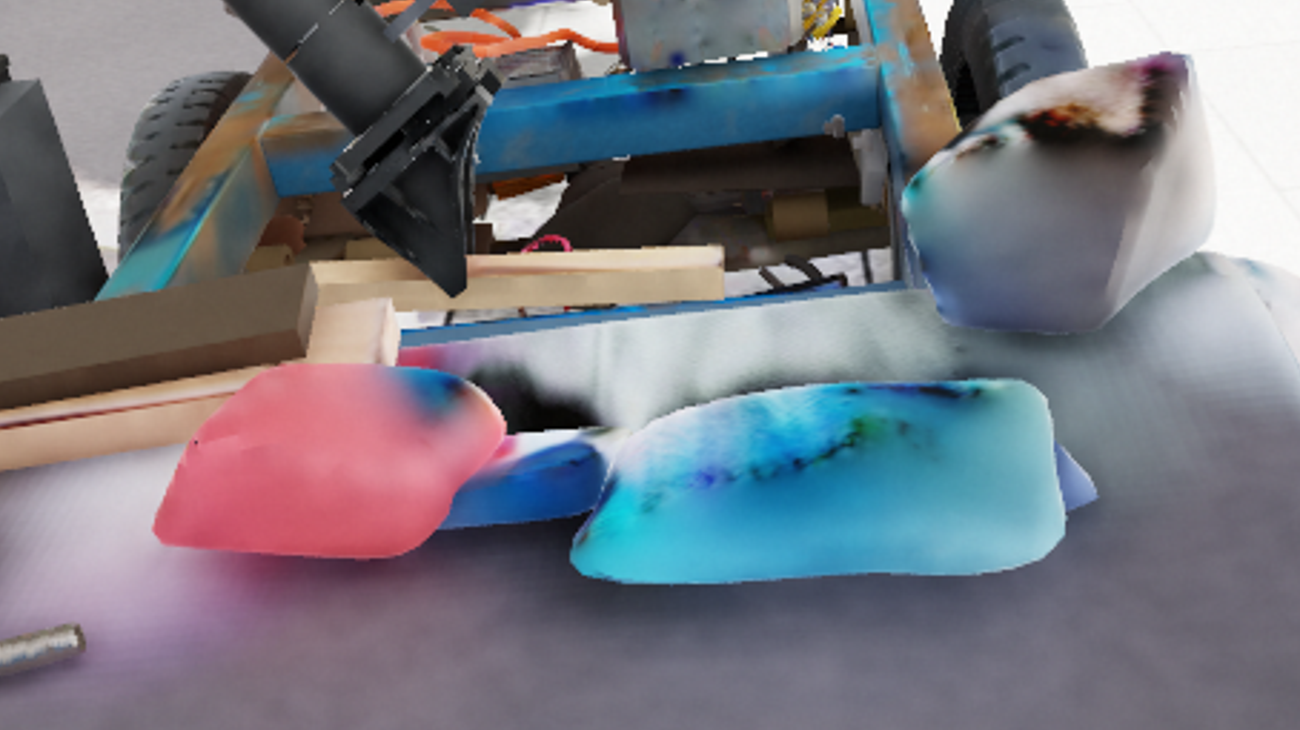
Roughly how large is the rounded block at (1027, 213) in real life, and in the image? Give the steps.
True size ≈ 11.0 cm
Edge pixels: (911, 240), (1216, 170)
Size in pixels = √((1216 − 911)² + (240 − 170)²) = 313 px
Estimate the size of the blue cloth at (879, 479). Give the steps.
True size ≈ 13.4 cm
Edge pixels: (601, 489), (1056, 473)
Size in pixels = √((1056 − 601)² + (489 − 473)²) = 455 px
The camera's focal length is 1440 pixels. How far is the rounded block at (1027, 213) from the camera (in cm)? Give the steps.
Distance = focal length × true size / size in pixels = 1440 × 11.0 / 313 = 50.6 cm
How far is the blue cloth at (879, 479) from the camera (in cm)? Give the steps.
Distance = focal length × true size / size in pixels = 1440 × 13.4 / 455 = 42.4 cm
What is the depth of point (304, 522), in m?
0.444
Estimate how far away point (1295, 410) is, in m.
0.466
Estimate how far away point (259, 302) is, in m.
0.572
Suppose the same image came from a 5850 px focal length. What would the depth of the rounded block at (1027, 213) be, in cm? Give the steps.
Distance = focal length × true size / size in pixels = 5850 × 11.0 / 313 = 205.6 cm
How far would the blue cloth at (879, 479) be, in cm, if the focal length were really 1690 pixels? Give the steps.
Distance = focal length × true size / size in pixels = 1690 × 13.4 / 455 = 49.8 cm
